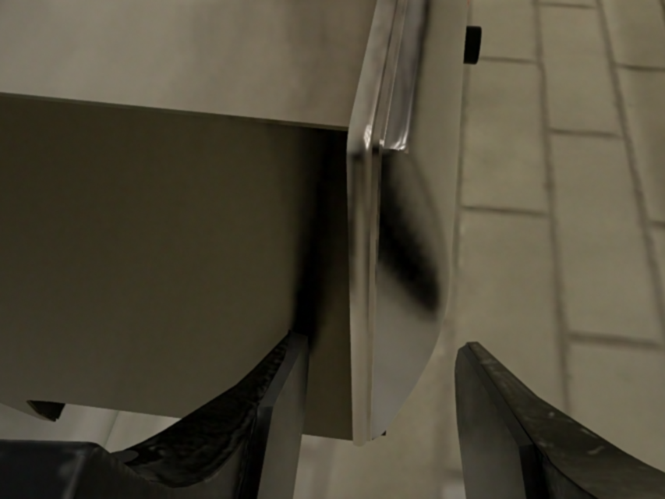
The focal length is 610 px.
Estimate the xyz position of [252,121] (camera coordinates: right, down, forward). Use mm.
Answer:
(-13, -21, 101)

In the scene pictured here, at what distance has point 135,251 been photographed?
0.135 metres

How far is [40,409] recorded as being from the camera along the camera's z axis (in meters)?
0.228

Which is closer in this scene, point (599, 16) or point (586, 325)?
point (586, 325)

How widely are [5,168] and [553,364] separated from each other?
0.359 metres

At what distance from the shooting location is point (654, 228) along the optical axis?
18.40 inches

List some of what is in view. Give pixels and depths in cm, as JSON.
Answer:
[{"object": "silver metallic box", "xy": [411, 42], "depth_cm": 12.0}]

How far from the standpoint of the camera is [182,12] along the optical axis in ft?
0.406

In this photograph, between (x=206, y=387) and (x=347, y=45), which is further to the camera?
(x=206, y=387)

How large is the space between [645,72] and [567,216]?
0.217 meters

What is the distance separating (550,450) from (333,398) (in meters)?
0.093

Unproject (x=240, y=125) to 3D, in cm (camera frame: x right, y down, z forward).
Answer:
(-1.5, -2.0, 10.2)

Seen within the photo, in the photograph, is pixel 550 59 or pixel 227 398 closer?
pixel 227 398

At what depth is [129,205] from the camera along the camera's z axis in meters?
0.123

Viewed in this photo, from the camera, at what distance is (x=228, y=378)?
0.578 feet

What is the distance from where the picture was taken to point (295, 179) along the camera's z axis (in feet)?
0.359

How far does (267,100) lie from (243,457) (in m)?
0.058

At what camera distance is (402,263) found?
127mm
